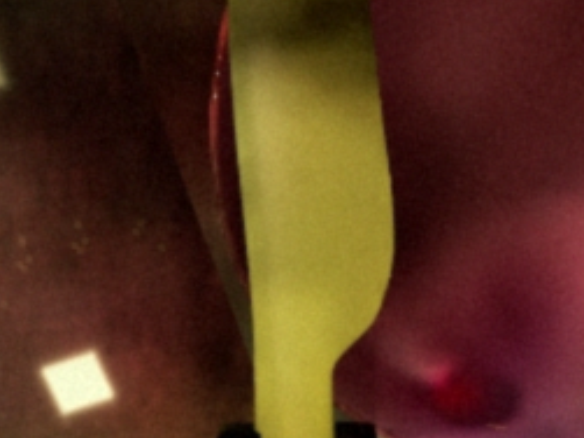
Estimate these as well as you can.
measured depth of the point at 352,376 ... 9.3 inches
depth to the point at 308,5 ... 4.7 inches
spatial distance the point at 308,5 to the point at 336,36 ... 0.2 inches
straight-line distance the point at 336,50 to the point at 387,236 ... 1.1 inches
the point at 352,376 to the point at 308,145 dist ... 4.7 inches
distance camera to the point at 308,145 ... 5.0 inches
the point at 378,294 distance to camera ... 5.3 inches
